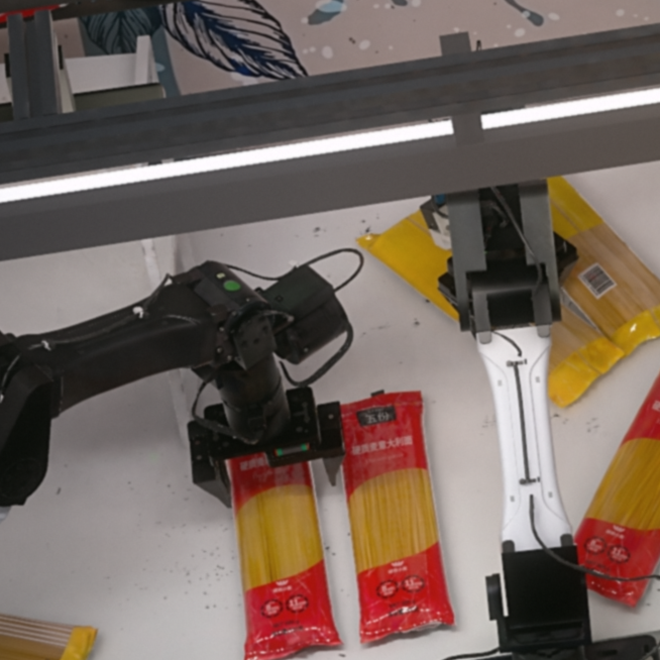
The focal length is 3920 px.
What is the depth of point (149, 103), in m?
2.621
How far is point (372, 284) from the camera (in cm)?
389.7
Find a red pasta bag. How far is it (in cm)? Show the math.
Position in the image: (408, 573)
Edges: (348, 520), (435, 507)
Apparent size = sqrt((435 - 348)^2 + (520 - 507)^2) = 88 px
Real size ≈ 8.3 cm
Depth = focal length * real size / apparent size = 3920 * 8.3 / 88 = 369.7 cm
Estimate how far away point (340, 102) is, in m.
2.611
